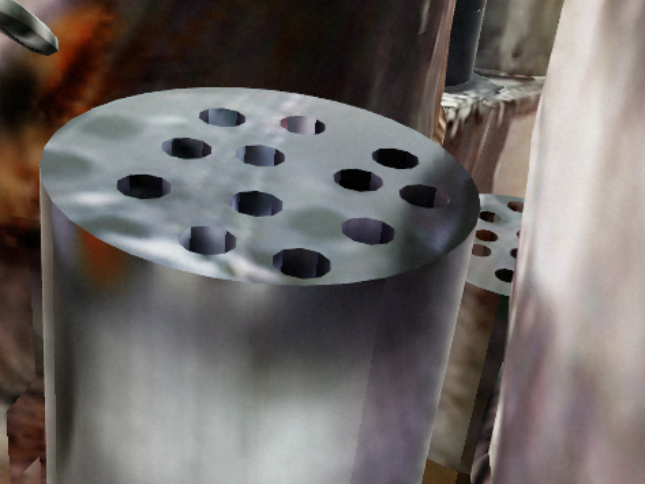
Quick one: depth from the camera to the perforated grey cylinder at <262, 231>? 0.227 metres
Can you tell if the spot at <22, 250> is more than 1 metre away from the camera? no
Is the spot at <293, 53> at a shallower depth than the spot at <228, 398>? no
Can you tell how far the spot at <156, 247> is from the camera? 0.216 metres
